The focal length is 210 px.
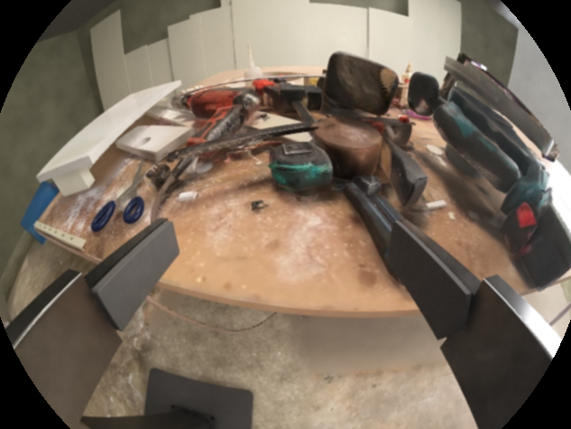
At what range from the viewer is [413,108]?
0.814ft

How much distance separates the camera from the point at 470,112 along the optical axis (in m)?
0.180

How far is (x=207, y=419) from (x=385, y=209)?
939mm

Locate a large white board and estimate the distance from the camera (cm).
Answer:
(73,166), 21.0 cm

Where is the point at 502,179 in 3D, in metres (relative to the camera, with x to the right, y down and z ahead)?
(0.245, -0.040, 0.142)

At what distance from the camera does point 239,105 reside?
29.4 centimetres

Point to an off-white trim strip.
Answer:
[69,237]

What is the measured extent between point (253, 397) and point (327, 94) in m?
0.944

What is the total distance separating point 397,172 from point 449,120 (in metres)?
0.110

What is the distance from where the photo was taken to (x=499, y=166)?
0.143m

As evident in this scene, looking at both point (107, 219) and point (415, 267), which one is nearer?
point (415, 267)

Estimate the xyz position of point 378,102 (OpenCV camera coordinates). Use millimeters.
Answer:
(124, -150, 234)

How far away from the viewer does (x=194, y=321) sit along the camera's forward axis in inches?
8.39

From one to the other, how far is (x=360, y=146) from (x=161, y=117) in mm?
500

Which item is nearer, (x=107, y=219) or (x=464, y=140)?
(x=464, y=140)

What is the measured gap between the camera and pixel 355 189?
0.663ft

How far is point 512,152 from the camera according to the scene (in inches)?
5.45

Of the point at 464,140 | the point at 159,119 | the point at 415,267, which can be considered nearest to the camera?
the point at 415,267

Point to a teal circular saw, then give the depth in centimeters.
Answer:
(508, 169), 13.3 centimeters

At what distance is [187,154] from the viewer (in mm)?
207
